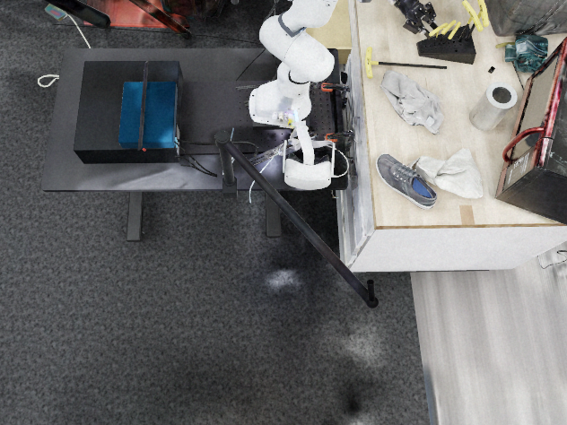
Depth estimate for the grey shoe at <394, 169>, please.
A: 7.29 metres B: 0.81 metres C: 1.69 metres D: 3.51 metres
C: 1.69 metres
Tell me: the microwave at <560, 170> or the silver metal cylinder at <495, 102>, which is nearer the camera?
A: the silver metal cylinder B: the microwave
B: the microwave
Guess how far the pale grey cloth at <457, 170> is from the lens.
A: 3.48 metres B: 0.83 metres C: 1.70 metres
C: 1.70 metres
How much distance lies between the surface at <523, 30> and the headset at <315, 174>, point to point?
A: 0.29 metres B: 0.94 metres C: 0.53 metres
B: 0.94 metres
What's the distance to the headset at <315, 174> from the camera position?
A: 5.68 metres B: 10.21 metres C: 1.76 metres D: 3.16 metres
C: 1.76 metres
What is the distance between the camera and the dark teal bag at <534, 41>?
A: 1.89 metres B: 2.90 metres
A: 1.89 metres
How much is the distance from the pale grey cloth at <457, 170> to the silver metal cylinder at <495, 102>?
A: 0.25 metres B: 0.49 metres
A: 0.25 metres
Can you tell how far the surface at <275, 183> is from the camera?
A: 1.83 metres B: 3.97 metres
A: 1.83 metres
